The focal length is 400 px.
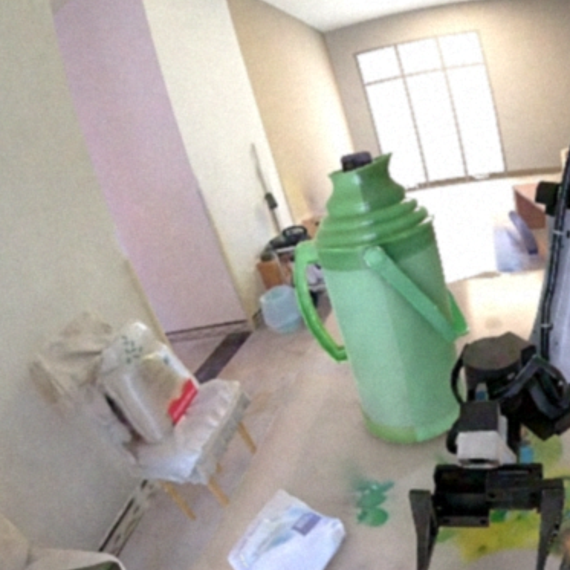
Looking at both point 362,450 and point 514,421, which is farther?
point 362,450

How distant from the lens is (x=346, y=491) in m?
0.47

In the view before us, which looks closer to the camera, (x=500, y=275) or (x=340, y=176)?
(x=340, y=176)

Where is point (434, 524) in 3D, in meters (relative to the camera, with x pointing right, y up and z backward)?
(0.129, -0.213, -0.287)

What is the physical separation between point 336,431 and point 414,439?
0.437 feet

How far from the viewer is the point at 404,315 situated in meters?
0.44

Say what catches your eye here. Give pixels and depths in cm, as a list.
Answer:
- green thermos (411, 298): 42.5 cm
- white tissue pack (286, 523): 38.2 cm

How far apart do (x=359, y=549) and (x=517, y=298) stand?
2.115 ft

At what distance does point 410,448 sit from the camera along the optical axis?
49.6cm

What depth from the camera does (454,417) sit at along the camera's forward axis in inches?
19.74

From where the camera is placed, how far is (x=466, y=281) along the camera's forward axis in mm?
918

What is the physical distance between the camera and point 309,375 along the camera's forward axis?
0.77 m

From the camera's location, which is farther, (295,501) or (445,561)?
(295,501)

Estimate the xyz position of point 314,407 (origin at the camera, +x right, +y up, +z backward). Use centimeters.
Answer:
(4.8, -21.3, -66.6)

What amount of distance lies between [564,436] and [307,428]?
0.40 m

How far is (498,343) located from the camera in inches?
13.19

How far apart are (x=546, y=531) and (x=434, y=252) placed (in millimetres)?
329

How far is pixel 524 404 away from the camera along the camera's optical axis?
0.35 meters
